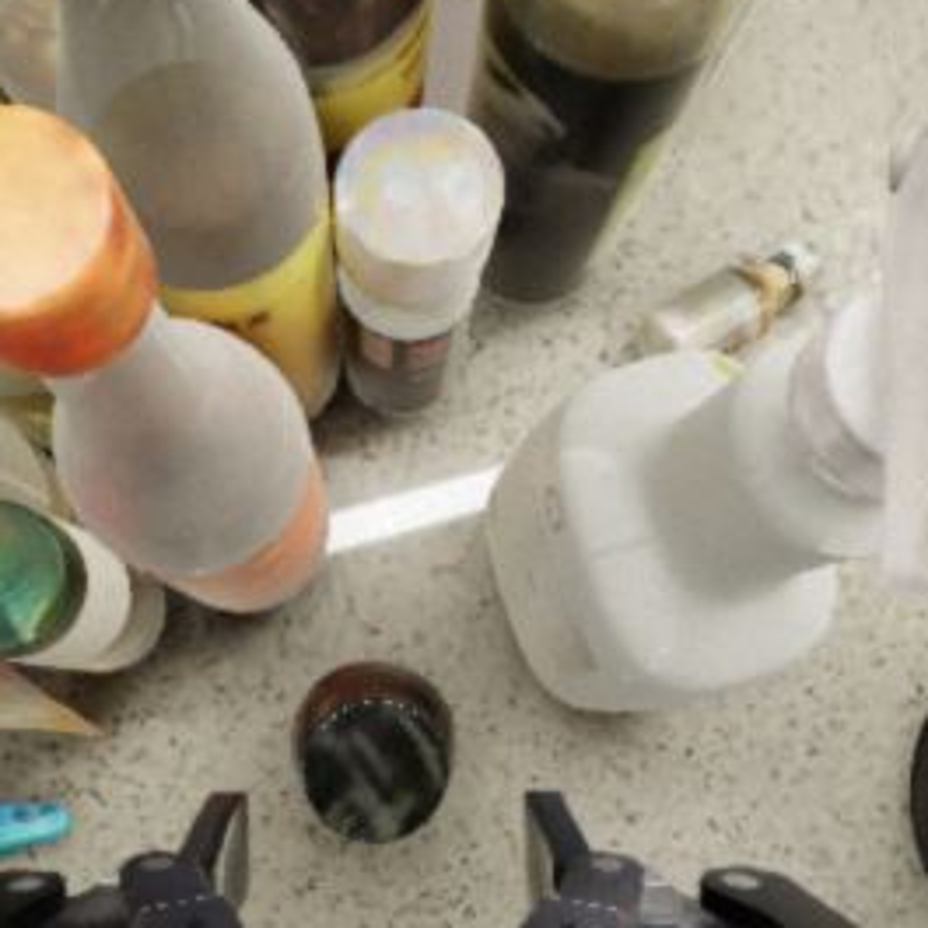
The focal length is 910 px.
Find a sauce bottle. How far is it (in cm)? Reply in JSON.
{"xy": [222, 428], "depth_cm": 19.9}
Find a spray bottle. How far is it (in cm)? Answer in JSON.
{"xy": [691, 576], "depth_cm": 20.9}
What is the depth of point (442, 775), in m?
0.203
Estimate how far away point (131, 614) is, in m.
0.307
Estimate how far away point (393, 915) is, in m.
0.350
